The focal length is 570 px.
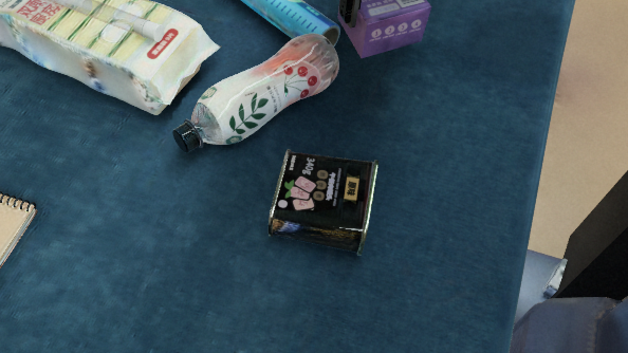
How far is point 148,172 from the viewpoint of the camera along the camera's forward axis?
0.624m

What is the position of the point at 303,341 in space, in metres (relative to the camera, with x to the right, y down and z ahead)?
(-0.010, 0.154, 0.522)

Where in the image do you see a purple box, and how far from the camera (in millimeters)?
(387, 23), 586 millimeters

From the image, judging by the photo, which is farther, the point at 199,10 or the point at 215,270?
the point at 199,10

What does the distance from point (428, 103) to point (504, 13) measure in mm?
197

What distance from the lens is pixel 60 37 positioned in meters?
0.646

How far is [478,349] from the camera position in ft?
1.740

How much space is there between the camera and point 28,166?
0.620 meters

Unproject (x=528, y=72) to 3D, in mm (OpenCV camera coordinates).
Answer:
(254, -123, 743)

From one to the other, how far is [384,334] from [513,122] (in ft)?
1.010

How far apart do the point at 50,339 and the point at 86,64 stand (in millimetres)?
323

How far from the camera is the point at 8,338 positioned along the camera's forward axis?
1.646 ft

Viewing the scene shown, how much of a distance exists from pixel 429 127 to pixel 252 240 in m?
0.250

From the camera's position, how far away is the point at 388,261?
22.74 inches

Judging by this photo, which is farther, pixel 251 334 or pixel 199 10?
pixel 199 10

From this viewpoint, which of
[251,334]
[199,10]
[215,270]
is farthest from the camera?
[199,10]

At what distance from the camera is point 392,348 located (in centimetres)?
52.5

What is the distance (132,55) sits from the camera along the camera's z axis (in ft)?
2.068
